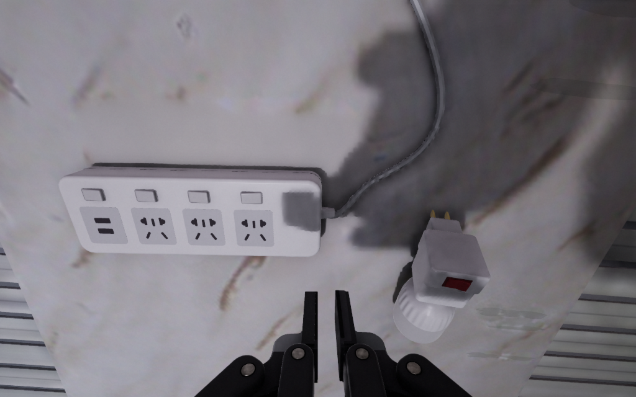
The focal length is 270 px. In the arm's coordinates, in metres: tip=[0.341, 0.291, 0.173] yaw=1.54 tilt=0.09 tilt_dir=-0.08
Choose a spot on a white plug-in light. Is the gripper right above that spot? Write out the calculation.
White plug-in light: at (451, 269)
Going straight down, the gripper lands at: (323, 214)
Gap right in the picture: about 0.090 m
Gap up in the picture: about -0.007 m
Picture right, in the arm's axes = (cos(yaw), sin(yaw)) = (cos(1.54), sin(1.54)) = (0.031, 1.000)
Picture up, in the arm's axes = (-sin(yaw), cos(yaw)) = (-1.000, 0.031)
Move = gap right * picture right + gap up * picture up = 0.090 * (0.031, 1.000) + (-0.007) * (-1.000, 0.031) = (0.010, 0.090) m
Goal = tip + move = (0.341, 0.291) + (0.010, 0.090) = (0.351, 0.381) m
Length of the move = sqrt(0.010^2 + 0.090^2) = 0.091 m
Lined up (within 0.02 m)? 0.091 >= 0.02, so no
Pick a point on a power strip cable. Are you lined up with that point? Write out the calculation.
Power strip cable: at (435, 52)
Going straight down, the gripper lands at: (323, 214)
Gap right in the picture: about 0.080 m
Gap up in the picture: about 0.136 m
Picture right, in the arm's axes = (cos(yaw), sin(yaw)) = (cos(1.54), sin(1.54)) = (0.031, 1.000)
Picture up, in the arm's axes = (-sin(yaw), cos(yaw)) = (-1.000, 0.031)
Move = gap right * picture right + gap up * picture up = 0.080 * (0.031, 1.000) + 0.136 * (-1.000, 0.031) = (-0.134, 0.084) m
Goal = tip + move = (0.341, 0.291) + (-0.134, 0.084) = (0.207, 0.375) m
Length of the move = sqrt((-0.134)^2 + 0.084^2) = 0.158 m
Lined up (within 0.02 m)? 0.158 >= 0.02, so no
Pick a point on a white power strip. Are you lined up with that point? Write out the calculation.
White power strip: at (205, 213)
Going straight down, the gripper lands at: (323, 214)
Gap right in the picture: about -0.098 m
Gap up in the picture: about 0.016 m
Picture right, in the arm's axes = (cos(yaw), sin(yaw)) = (cos(1.54), sin(1.54)) = (0.031, 1.000)
Picture up, in the arm's axes = (-sin(yaw), cos(yaw)) = (-1.000, 0.031)
Move = gap right * picture right + gap up * picture up = -0.098 * (0.031, 1.000) + 0.016 * (-1.000, 0.031) = (-0.019, -0.098) m
Goal = tip + move = (0.341, 0.291) + (-0.019, -0.098) = (0.322, 0.193) m
Length of the move = sqrt((-0.019)^2 + (-0.098)^2) = 0.100 m
Lined up (within 0.02 m)? 0.100 >= 0.02, so no
